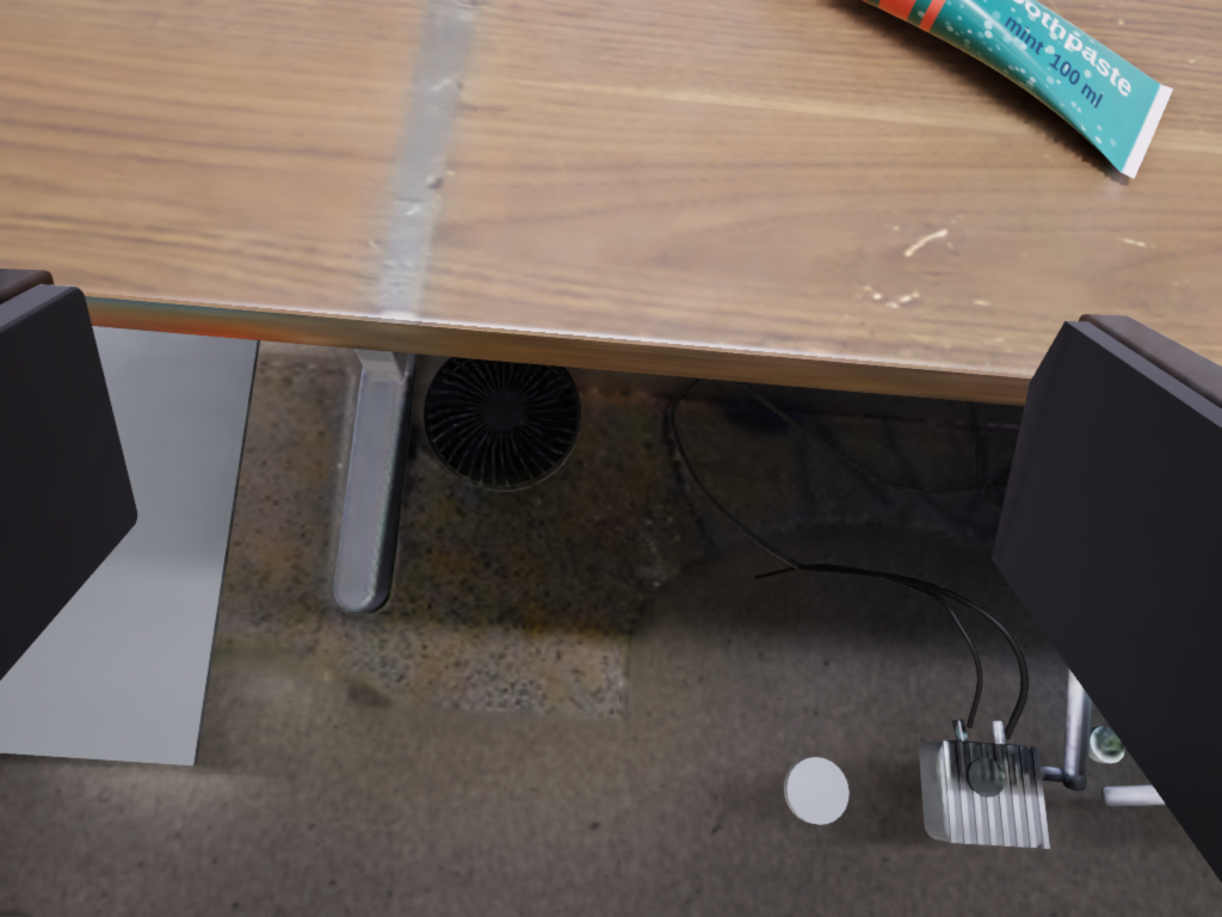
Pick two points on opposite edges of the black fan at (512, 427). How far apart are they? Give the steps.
Real span ≈ 20.4 cm
Edges: (423, 420), (578, 433)
Apparent span = sqrt((578 - 423)^2 + (433 - 420)^2) = 156 px
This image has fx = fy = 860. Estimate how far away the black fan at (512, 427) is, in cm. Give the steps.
Distance = focal length * real span / apparent span = 860 * 20.4 / 156 = 112.5 cm
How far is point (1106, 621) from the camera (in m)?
0.065
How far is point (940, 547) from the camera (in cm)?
120.4
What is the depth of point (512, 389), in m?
1.140
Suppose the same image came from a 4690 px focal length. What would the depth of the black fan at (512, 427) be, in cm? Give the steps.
Distance = focal length * real span / apparent span = 4690 * 20.4 / 156 = 613.3 cm
